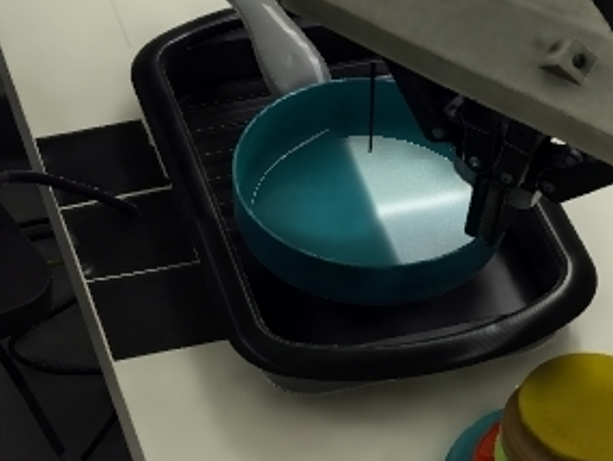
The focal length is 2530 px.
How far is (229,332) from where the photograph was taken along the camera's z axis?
39.49 inches

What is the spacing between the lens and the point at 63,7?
4.001 ft

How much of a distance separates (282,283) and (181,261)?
46 mm

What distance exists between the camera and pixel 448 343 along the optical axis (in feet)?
3.249

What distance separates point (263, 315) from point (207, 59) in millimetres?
159

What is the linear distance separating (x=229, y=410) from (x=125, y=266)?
0.098 m

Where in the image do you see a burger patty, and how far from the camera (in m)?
(512, 438), 0.928 m

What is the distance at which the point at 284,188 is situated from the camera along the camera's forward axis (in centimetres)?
106.9

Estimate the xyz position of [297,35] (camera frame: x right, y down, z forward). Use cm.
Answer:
(-0.4, -8.5, 110.3)

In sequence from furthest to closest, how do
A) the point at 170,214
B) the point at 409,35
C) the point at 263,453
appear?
the point at 170,214 > the point at 263,453 > the point at 409,35

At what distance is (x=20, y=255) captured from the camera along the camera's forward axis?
1043mm

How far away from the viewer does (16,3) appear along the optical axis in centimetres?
122.2

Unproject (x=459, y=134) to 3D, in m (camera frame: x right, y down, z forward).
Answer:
(0.060, -0.038, 0.991)

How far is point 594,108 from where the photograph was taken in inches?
32.24

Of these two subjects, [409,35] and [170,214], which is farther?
[170,214]

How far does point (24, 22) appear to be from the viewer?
1.210 metres

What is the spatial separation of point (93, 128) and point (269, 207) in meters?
0.125
